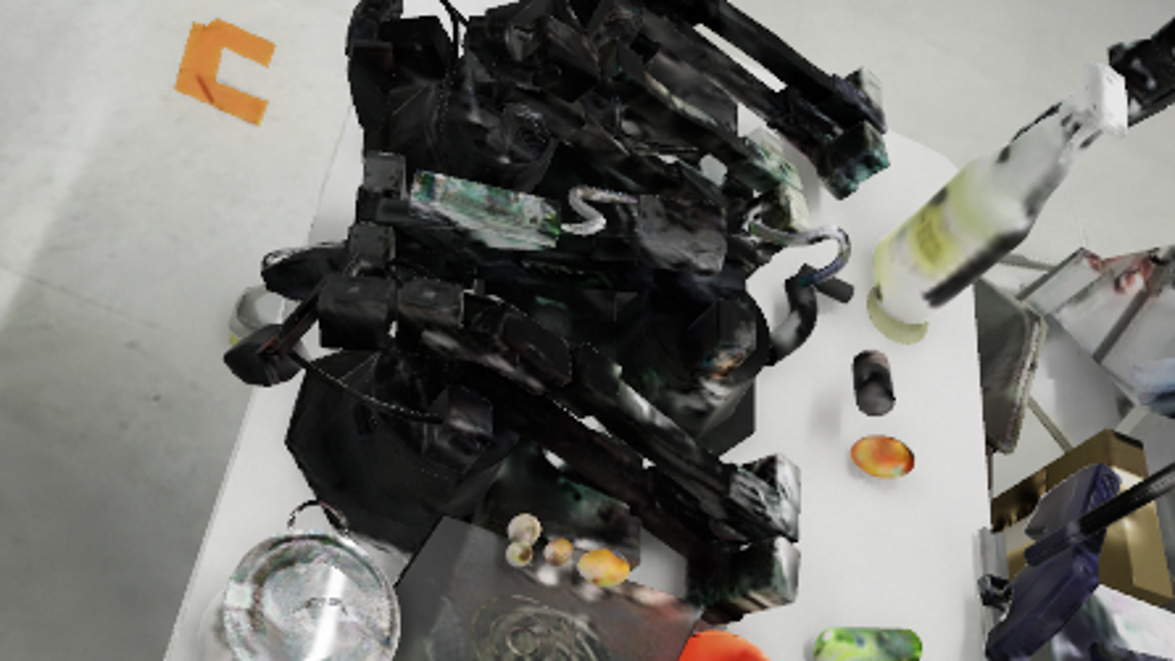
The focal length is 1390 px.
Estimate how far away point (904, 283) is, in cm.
118.0
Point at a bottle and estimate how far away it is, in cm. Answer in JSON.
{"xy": [944, 267], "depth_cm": 115.1}
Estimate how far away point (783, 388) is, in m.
1.108
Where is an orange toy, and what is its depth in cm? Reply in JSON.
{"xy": [891, 456], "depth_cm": 107.1}
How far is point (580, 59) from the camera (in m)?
0.981
